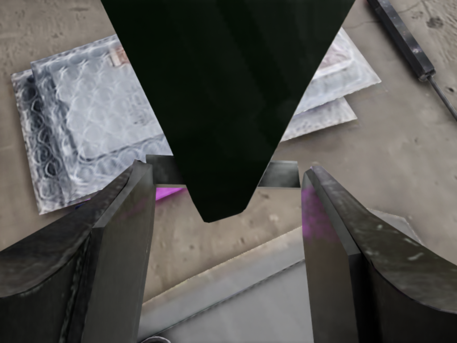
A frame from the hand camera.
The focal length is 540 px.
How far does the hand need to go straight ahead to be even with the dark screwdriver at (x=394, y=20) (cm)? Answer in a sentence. Ignoring sideways offset, the dark screwdriver at (x=394, y=20) is ahead of the fingertips along the gripper's axis by 18.3 centimeters.
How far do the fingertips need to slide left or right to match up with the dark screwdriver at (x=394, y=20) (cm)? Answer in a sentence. Compared with the fingertips, the dark screwdriver at (x=394, y=20) sits off to the side by 10.1 centimeters right.
